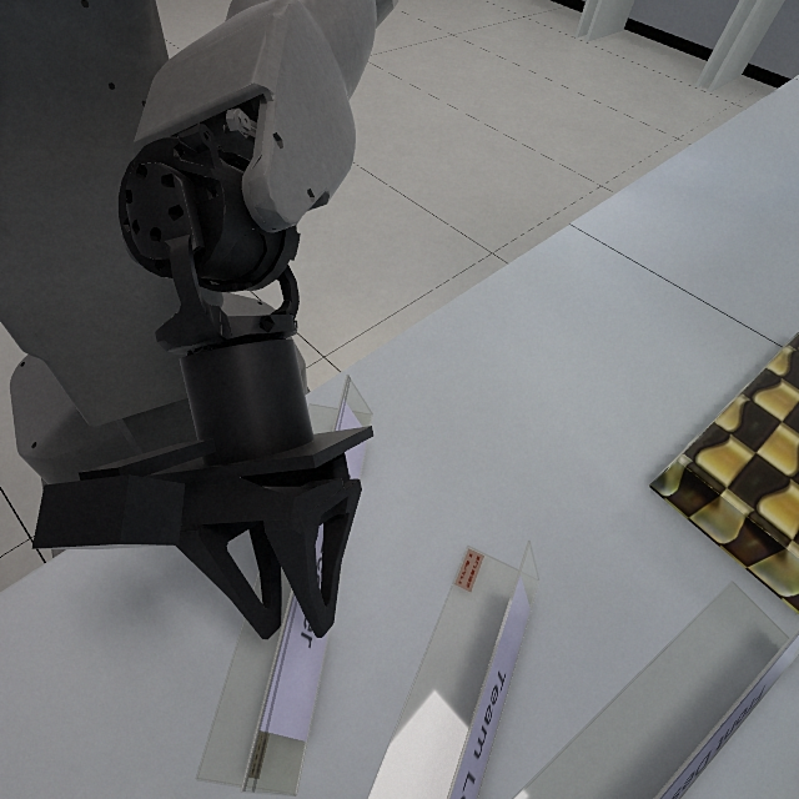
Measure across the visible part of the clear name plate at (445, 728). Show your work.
Real size ≈ 5.4 cm
Edge pixels: (422, 659), (508, 693)
Apparent size = sqrt((508 - 422)^2 + (693 - 659)^2) = 92 px
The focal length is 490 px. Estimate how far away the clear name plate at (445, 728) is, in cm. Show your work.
Distance from the camera = focal length * real size / apparent size = 490 * 5.4 / 92 = 28.8 cm
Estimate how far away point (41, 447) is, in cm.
77.0
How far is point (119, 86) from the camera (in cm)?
33.5
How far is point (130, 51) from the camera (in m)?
0.324
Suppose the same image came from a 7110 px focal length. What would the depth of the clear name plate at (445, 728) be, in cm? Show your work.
Distance from the camera = focal length * real size / apparent size = 7110 * 5.4 / 92 = 417.3 cm
